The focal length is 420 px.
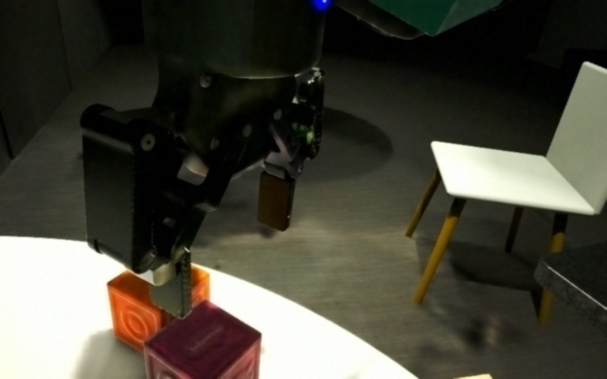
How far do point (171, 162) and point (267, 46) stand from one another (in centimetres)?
7.1

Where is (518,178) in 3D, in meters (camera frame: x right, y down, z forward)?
(0.704, -0.035, 1.388)

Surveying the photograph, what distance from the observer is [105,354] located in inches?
12.51

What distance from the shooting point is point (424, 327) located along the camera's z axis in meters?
1.37

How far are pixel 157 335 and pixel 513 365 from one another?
1.30 m

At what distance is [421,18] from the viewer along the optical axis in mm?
93

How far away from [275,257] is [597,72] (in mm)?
1249

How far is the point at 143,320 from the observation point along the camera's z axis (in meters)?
0.30

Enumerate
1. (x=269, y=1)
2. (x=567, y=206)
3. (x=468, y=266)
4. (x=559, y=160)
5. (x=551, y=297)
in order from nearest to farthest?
(x=269, y=1), (x=567, y=206), (x=551, y=297), (x=559, y=160), (x=468, y=266)

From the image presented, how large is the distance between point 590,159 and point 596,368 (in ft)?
2.10

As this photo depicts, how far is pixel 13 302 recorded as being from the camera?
0.35m

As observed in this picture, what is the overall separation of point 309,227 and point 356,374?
151.6 cm

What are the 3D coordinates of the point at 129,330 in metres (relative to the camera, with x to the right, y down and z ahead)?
(-0.131, 0.106, 0.318)

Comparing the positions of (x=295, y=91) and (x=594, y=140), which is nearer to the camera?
(x=295, y=91)

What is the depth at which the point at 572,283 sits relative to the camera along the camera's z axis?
16.36 inches

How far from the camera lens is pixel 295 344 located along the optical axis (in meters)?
0.34

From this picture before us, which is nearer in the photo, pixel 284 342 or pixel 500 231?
pixel 284 342

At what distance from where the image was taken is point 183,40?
0.15 m

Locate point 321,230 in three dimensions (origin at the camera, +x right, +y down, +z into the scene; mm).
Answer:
(77, 176, 1826)

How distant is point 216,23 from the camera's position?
0.478ft

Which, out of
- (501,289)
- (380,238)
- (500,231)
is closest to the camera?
(501,289)

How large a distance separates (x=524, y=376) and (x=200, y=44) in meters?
1.42

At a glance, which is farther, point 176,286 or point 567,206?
point 567,206
